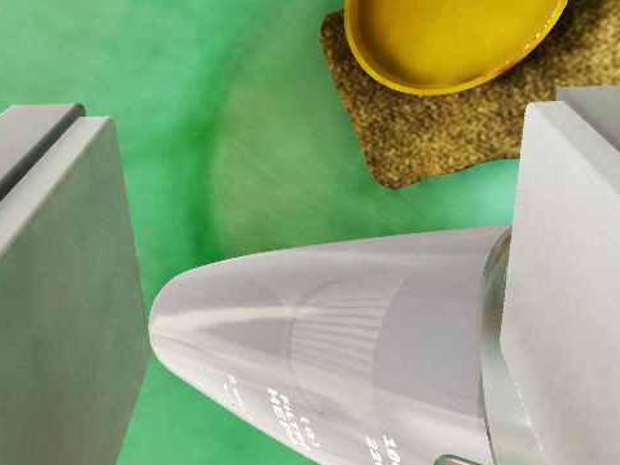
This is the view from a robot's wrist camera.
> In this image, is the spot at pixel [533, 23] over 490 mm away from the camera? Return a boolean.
False
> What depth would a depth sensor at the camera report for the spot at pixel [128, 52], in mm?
264 mm
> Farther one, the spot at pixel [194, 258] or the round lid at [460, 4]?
The spot at pixel [194, 258]
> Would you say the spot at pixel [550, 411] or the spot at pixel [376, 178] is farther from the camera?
The spot at pixel [376, 178]
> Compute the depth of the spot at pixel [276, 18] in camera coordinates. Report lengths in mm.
298 mm
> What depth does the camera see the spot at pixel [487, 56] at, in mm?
237 mm
